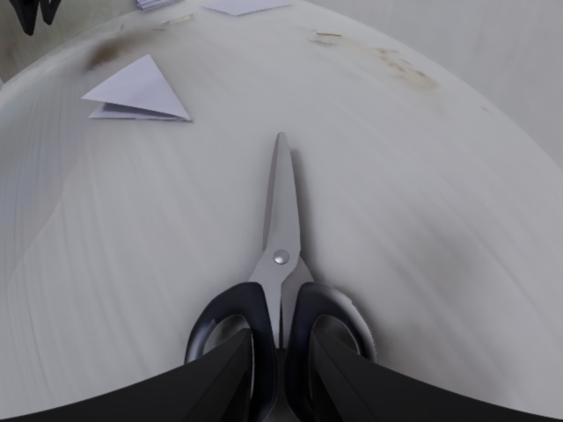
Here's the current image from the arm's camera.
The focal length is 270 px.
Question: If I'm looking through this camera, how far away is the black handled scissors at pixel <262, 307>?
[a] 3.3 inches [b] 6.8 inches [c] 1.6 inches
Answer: a

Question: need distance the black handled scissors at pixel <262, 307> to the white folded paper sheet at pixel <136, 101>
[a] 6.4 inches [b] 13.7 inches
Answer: a

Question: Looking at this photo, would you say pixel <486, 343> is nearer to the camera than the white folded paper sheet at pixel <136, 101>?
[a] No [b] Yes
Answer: b

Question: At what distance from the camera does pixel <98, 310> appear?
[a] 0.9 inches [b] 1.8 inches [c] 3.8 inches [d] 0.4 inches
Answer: c

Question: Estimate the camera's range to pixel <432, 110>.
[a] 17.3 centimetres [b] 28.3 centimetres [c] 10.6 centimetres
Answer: a

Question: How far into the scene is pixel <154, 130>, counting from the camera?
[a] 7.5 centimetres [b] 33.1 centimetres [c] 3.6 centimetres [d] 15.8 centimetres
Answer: d

